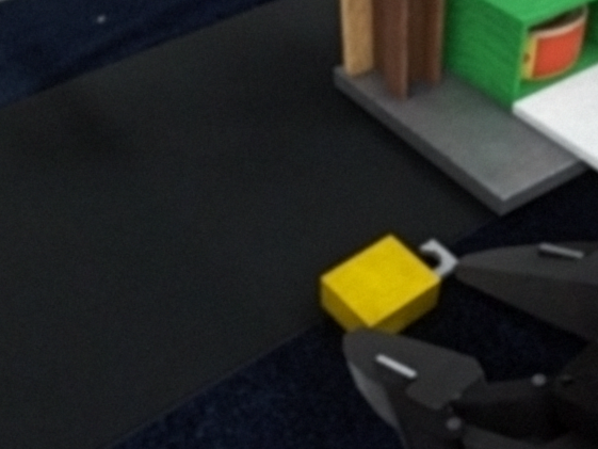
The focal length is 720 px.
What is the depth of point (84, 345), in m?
0.352
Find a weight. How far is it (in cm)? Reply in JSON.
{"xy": [376, 302], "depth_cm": 33.4}
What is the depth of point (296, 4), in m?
0.574
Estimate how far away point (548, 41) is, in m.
0.428
